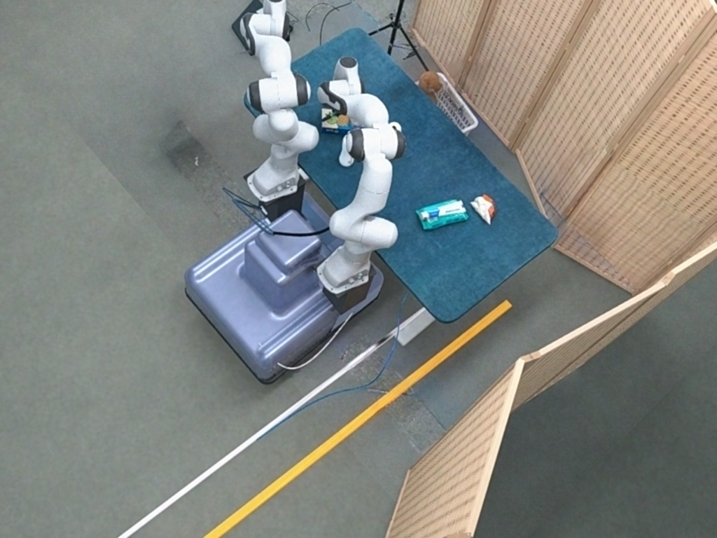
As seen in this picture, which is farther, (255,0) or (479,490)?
(255,0)

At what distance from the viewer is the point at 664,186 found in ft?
11.776

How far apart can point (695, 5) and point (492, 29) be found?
138.0cm

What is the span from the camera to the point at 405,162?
11.905 feet

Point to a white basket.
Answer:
[467,129]

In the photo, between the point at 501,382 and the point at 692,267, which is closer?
the point at 501,382

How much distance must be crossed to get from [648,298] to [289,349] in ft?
5.401

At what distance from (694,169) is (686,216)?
314 mm

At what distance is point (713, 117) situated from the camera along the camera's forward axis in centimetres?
314.7

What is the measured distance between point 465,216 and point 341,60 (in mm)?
849

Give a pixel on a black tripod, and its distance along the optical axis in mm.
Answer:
(394, 26), 4406 mm

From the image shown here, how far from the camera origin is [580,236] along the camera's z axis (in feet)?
13.712

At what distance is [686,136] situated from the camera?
10.816 ft

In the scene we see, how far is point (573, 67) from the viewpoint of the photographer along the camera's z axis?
379.3cm

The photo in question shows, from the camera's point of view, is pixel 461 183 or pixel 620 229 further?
pixel 620 229

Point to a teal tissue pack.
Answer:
(450, 218)

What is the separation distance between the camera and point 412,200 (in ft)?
11.665

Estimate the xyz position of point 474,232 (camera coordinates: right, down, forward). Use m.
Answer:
(0.495, -0.157, 3.532)

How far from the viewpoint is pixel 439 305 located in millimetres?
3376

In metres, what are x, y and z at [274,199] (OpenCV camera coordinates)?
(-0.350, -0.292, 3.462)
